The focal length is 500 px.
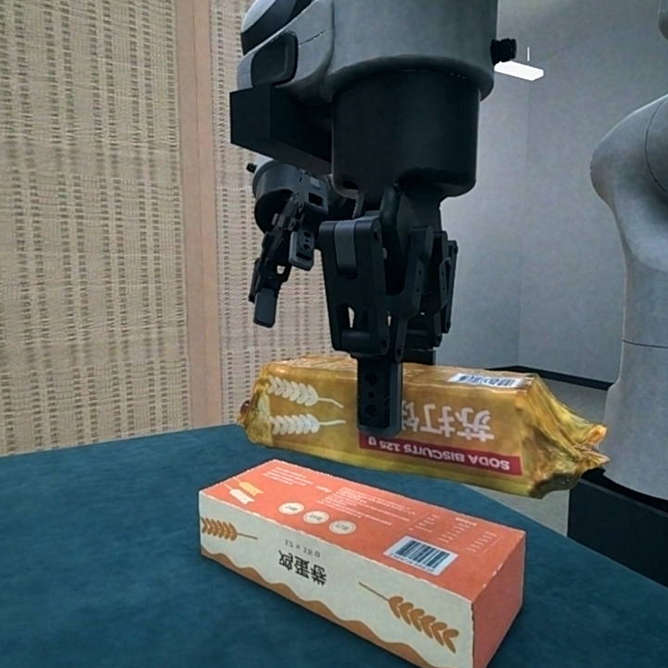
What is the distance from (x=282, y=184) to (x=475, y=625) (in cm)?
42.4

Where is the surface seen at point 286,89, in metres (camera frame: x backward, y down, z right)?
(-0.257, -0.124, -0.024)

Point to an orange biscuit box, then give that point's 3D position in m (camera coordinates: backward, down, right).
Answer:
(451, 560), at (-0.290, 0.132, 0.069)

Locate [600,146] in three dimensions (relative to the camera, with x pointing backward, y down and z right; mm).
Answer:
(-559, -209, 298)

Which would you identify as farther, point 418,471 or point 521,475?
point 418,471

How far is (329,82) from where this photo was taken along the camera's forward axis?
0.244 meters

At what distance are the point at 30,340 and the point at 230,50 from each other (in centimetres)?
71.4

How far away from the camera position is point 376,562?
0.949 ft

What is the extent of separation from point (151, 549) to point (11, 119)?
32.47 inches

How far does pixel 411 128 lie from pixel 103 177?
0.901 metres

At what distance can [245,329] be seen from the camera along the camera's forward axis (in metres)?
1.143

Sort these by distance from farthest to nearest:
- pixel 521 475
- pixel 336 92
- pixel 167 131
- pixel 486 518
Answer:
pixel 167 131, pixel 486 518, pixel 336 92, pixel 521 475

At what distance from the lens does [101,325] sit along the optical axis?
98.4 cm

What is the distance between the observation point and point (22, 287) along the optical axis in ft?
2.964

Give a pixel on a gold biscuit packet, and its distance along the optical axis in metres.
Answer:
(481, 432), 0.234 metres

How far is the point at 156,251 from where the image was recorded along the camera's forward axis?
103.1cm

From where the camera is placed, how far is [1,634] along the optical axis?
30.8 centimetres

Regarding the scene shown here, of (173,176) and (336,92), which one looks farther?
(173,176)

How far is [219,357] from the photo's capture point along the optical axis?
1.120 m
